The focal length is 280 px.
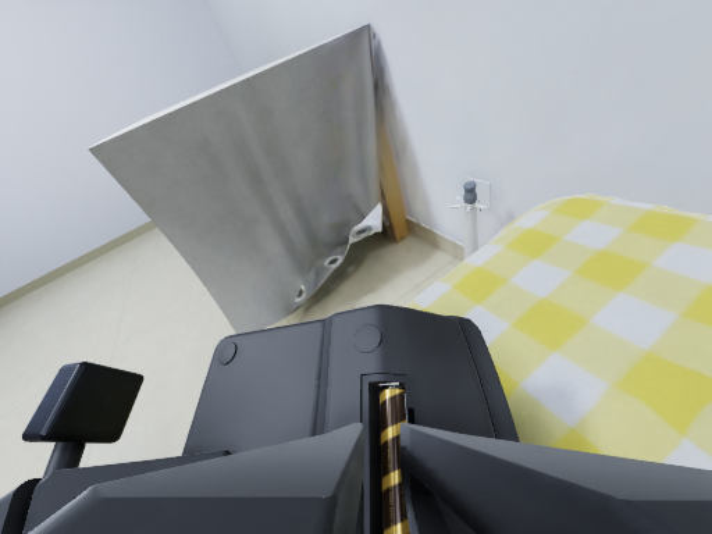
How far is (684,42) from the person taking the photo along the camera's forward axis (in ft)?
1.20

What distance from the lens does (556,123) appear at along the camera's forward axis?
0.54m

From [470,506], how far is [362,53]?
1033mm

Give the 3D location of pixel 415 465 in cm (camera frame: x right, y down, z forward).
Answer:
(1.4, 4.5, 6.4)

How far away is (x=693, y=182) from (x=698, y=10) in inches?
9.02

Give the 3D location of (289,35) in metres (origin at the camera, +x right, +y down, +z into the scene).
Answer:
(-0.295, -1.035, 1.243)

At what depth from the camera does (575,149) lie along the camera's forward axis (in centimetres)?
54.3

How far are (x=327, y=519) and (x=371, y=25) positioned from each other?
3.486ft

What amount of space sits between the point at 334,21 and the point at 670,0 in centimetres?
89.0

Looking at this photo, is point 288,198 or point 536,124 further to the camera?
point 288,198

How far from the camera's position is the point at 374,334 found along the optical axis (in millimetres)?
113

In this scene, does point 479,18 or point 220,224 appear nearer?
point 479,18

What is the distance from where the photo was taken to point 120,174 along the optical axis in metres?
0.70

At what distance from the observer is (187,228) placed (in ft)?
2.64

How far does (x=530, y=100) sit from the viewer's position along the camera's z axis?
0.56 m

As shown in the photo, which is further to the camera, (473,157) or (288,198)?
(288,198)

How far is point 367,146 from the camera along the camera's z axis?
0.97m

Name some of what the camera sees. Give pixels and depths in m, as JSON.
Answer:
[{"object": "light grey pole stand", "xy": [469, 198], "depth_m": 0.708}]
